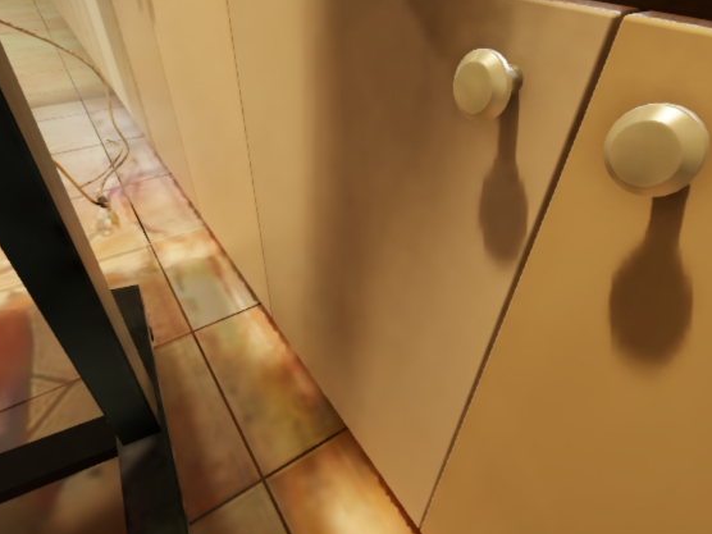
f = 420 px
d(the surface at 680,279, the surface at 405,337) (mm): 227
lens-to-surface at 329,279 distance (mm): 467
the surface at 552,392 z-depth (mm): 246
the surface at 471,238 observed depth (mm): 256
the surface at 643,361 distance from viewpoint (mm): 192
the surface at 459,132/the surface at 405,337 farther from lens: surface at 405,337
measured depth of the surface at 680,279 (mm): 167
